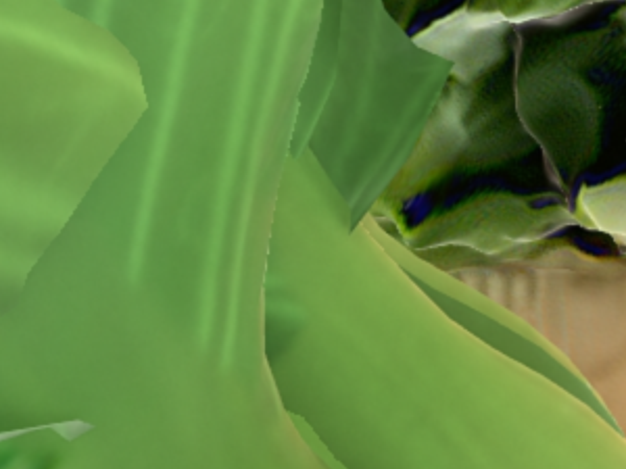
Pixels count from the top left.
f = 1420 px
Input: From the camera's point of view, is the point at x=178, y=388 or the point at x=458, y=399 farther away? Tell me briefly.
Output: It would be the point at x=458, y=399.
Input: From the camera's point of view, is the point at x=378, y=149 or the point at x=464, y=205 farther away? Tell me briefly.
Output: It would be the point at x=464, y=205.
Input: From the camera's point of view, is the point at x=359, y=180 or the point at x=122, y=259 farther away? Tell me briefly.
Output: It would be the point at x=359, y=180.
